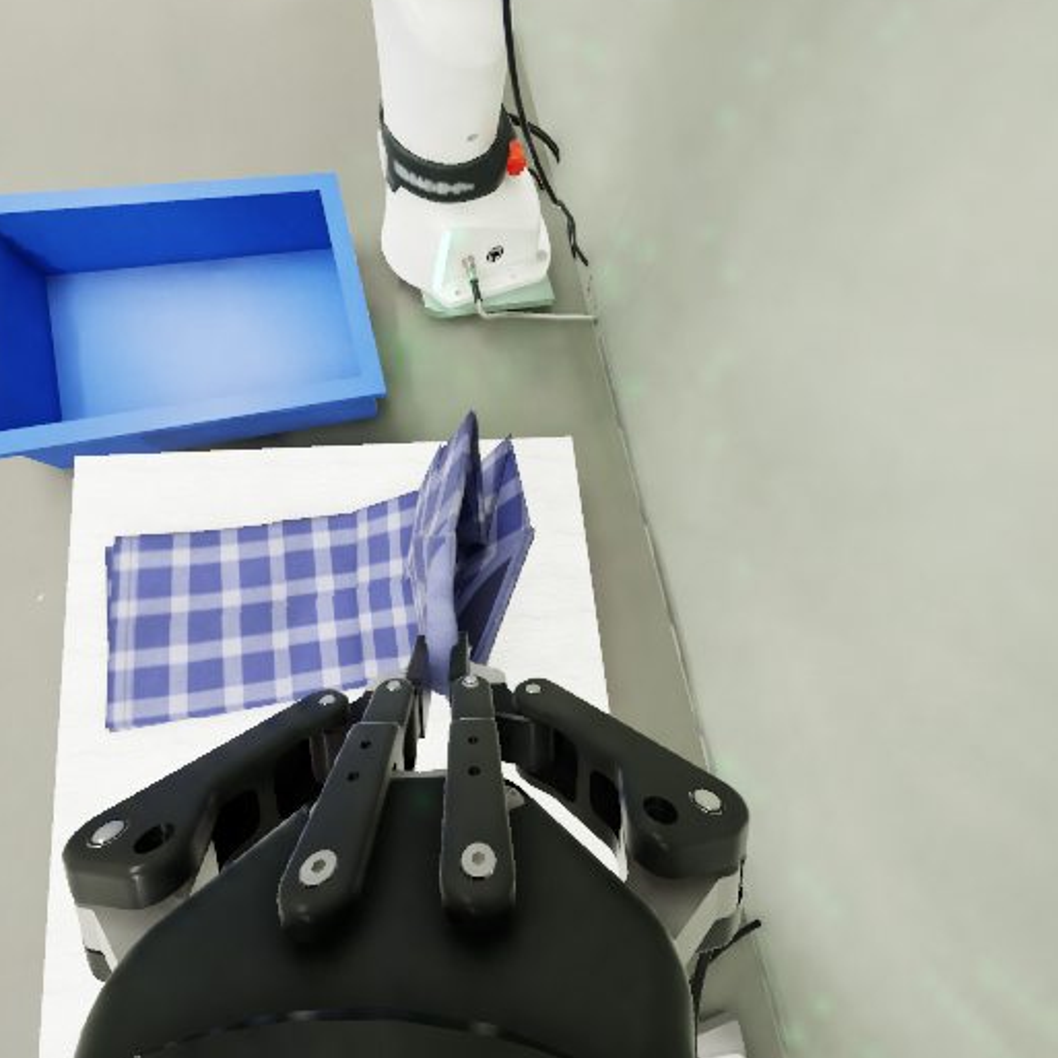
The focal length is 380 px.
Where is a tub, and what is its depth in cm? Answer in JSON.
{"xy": [114, 343], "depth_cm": 44.9}
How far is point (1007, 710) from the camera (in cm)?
21.2
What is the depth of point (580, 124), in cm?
49.4
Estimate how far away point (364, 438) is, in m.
0.475
